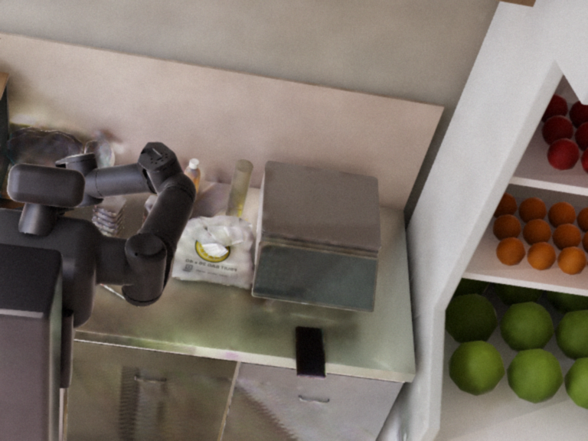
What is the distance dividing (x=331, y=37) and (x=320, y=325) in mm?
767

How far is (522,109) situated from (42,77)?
4.271 feet

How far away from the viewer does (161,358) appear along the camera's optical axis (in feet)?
8.36

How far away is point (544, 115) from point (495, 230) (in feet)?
1.19

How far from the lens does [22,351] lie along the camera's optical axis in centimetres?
173.3

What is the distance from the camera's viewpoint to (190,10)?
96.56 inches

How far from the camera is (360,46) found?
252.2cm

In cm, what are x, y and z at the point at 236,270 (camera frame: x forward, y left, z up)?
(263.2, 15.9, -13.8)

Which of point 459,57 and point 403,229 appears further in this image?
point 403,229

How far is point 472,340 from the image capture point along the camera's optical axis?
107.91 inches

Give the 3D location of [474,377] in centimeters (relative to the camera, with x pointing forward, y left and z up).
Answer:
(261.0, -49.2, -42.7)

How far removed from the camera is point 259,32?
249.8cm

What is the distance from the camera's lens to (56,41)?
2.53 meters

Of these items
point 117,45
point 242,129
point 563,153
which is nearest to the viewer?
point 563,153

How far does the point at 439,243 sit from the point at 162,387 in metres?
0.86

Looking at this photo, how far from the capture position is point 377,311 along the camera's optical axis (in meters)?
2.66

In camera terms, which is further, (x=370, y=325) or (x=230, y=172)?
(x=230, y=172)

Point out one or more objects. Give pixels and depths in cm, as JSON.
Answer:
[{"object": "grey-brown block", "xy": [295, 214], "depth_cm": 261.9}, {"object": "black rectangular slab", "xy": [308, 338], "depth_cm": 253.9}]
